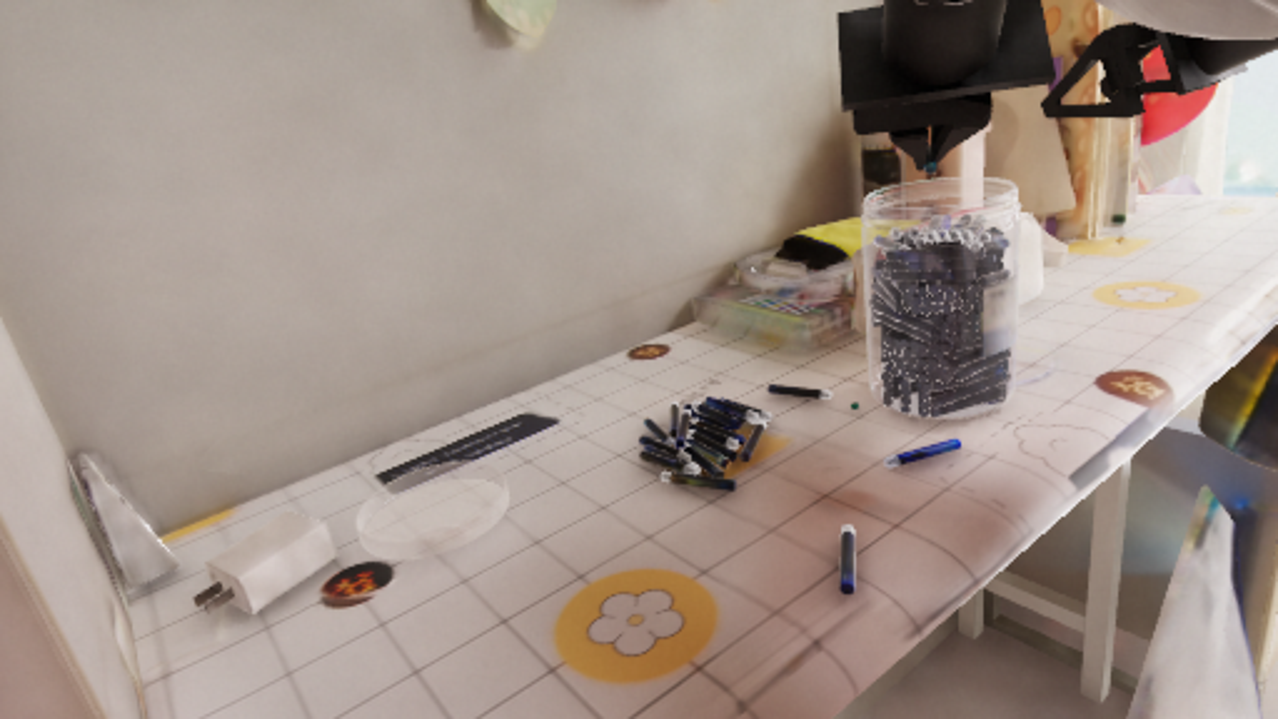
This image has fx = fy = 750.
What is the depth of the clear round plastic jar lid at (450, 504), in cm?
47.9
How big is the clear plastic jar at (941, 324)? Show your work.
True size ≈ 17.5 cm
Opposite edges: (941, 177), (941, 418)
Size in pixels = 418 − 177 = 241 px
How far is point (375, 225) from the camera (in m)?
0.574
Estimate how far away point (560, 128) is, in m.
0.654
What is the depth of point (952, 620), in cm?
130.8
